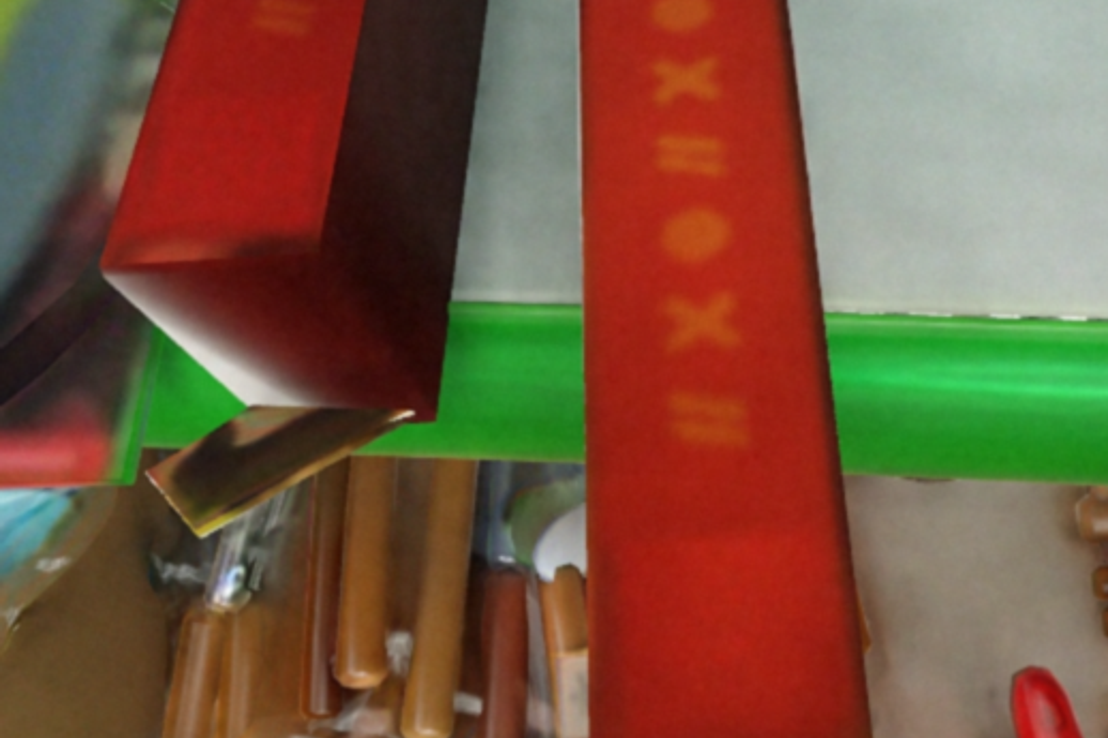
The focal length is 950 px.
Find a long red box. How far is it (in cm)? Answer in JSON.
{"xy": [773, 657], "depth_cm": 9.9}
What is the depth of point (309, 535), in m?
0.470
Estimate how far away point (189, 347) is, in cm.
13.6
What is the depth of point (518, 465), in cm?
49.7
